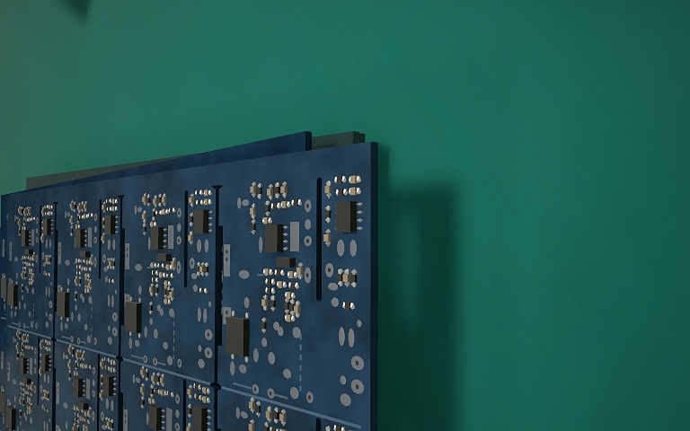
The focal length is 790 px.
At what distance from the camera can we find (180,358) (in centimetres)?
17.9

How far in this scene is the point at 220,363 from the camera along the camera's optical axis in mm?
165

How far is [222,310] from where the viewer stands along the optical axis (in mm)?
165

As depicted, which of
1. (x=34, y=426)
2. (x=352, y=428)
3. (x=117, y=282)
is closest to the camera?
(x=352, y=428)

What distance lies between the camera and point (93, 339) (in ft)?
0.717

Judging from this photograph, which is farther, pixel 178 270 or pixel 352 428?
pixel 178 270

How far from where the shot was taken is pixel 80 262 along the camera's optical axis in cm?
22.7

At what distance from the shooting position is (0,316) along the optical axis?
301 mm

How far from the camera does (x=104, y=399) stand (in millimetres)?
212

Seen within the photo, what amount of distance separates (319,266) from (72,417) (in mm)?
126

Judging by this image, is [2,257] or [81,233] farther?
[2,257]

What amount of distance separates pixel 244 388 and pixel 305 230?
3.7cm

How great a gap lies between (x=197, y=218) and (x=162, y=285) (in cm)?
2.5

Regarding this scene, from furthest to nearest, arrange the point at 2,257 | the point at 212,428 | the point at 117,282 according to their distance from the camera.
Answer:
1. the point at 2,257
2. the point at 117,282
3. the point at 212,428

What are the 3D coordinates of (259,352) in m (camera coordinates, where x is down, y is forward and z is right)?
(0.026, 0.154, -0.017)

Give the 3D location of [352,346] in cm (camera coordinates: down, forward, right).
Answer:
(2.2, 13.2, 0.1)

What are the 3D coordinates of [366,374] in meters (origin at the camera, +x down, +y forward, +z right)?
(0.026, 0.129, 0.003)

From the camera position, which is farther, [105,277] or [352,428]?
[105,277]

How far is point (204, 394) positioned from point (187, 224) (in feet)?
0.125

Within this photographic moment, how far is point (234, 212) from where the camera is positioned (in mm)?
162

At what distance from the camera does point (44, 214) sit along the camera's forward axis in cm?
25.2

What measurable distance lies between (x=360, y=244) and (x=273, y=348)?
3.2 cm

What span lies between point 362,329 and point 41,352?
0.159m
